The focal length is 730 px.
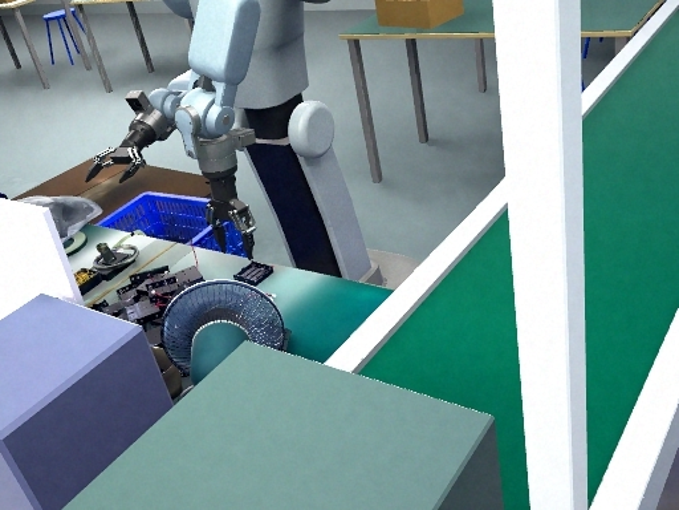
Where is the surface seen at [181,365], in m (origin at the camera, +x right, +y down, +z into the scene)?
(-0.236, 0.165, 1.079)

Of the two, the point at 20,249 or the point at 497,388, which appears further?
the point at 497,388

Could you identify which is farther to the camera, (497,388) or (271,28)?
(271,28)

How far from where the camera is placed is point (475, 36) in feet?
9.135

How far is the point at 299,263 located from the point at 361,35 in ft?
4.469

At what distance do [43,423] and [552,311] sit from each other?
568 mm

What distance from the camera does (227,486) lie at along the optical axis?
0.689 meters

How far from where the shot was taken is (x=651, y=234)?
137.9 centimetres

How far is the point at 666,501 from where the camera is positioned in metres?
1.718

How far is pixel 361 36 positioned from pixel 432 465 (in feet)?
8.727

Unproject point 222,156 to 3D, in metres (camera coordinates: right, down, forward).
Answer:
(-0.219, -0.184, 1.353)

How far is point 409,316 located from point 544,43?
0.903 meters

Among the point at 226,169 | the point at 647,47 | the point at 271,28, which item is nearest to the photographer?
the point at 226,169

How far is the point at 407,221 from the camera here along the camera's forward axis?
311.5 centimetres

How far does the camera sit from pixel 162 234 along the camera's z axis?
2408 millimetres

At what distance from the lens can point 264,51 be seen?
1.656 meters

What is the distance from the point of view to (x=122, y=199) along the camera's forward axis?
291.8 cm

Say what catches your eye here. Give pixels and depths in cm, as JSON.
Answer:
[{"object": "piled battery holder", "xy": [149, 314], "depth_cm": 141.5}, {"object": "black battery holder", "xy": [263, 275], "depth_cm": 150.0}]
